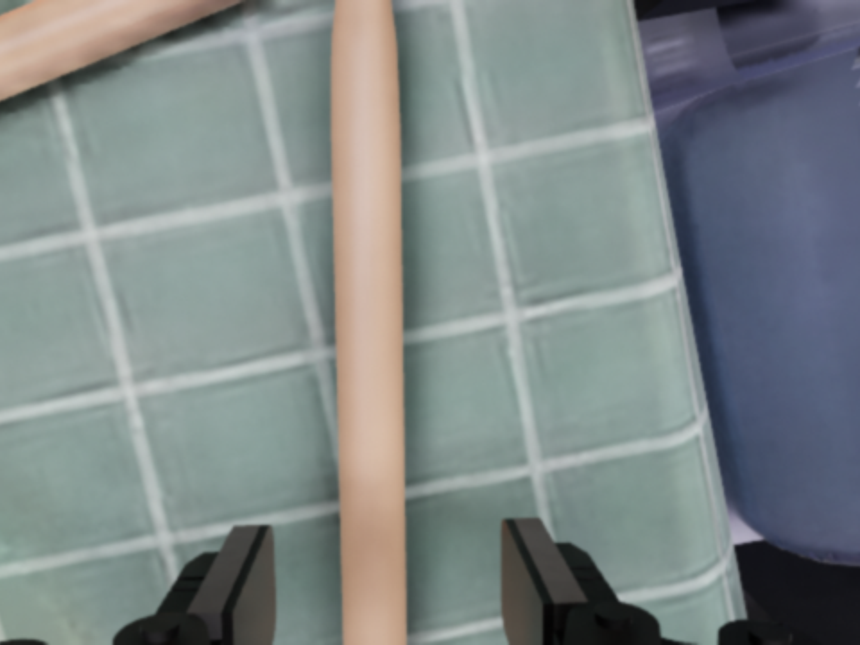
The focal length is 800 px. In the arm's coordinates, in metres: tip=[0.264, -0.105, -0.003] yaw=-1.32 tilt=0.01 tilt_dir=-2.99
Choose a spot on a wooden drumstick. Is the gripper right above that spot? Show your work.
Wooden drumstick: pixel (357, 242)
Spot straight below the gripper: (387, 503)
Offset right in the picture: about -0.005 m
Offset up in the picture: about 0.060 m
Picture right, in the arm's axes = (cos(yaw), sin(yaw)) = (cos(-1.32), sin(-1.32)) = (0.248, -0.969)
Picture up, in the arm's axes = (-sin(yaw), cos(yaw)) = (0.969, 0.248)
Move = offset right * picture right + offset up * picture up = -0.005 * (0.248, -0.969) + 0.060 * (0.969, 0.248) = (0.057, 0.020) m
Goal = tip + move = (0.264, -0.105) + (0.057, 0.020) = (0.321, -0.085) m
Length of the move = sqrt(0.057^2 + 0.020^2) = 0.060 m
Lined up (within 0.02 m)? 0.060 >= 0.02, so no
